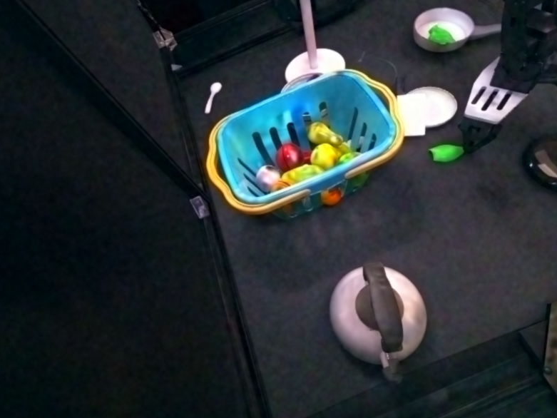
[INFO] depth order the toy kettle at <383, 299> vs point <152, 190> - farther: Point <152, 190>
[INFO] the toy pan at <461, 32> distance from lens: 58 cm
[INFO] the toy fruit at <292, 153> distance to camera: 47 cm
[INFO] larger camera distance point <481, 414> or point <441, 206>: Point <441, 206>
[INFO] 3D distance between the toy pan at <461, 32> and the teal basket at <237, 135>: 54 cm
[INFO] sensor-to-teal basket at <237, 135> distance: 46 cm
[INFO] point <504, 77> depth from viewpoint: 34 cm
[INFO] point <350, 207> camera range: 46 cm
